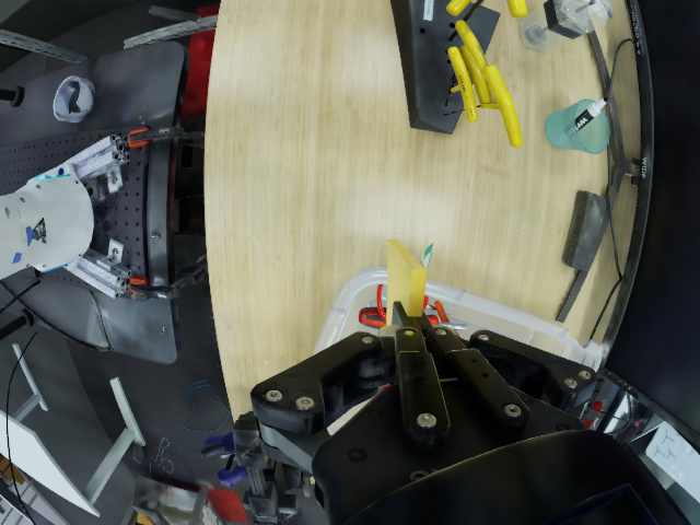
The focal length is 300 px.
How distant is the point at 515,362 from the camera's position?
0.104m

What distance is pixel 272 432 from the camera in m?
0.080

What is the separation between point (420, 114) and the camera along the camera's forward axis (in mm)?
345

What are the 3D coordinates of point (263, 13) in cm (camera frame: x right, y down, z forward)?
(-12.0, -34.3, 30.8)

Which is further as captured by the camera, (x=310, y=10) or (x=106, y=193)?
(x=106, y=193)

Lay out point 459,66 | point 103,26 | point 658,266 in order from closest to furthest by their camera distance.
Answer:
point 459,66
point 658,266
point 103,26

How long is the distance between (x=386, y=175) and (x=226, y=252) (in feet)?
0.795

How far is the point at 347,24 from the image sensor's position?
319 millimetres

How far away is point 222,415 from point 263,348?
132.7cm

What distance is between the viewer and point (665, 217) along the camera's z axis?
27.8 centimetres

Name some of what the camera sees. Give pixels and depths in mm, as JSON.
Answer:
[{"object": "thin rectangular block", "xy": [411, 275], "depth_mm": 142}, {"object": "yellow hex key", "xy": [468, 58], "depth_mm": 232}]

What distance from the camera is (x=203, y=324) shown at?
1.259 metres

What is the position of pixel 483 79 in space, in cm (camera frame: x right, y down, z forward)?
(12.8, -17.6, 23.5)

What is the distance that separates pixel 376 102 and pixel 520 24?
0.281 m

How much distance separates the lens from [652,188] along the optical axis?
29.6 cm

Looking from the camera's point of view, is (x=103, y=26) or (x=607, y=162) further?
(x=103, y=26)

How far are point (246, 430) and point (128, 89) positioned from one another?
0.588 meters

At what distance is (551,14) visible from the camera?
0.783 ft
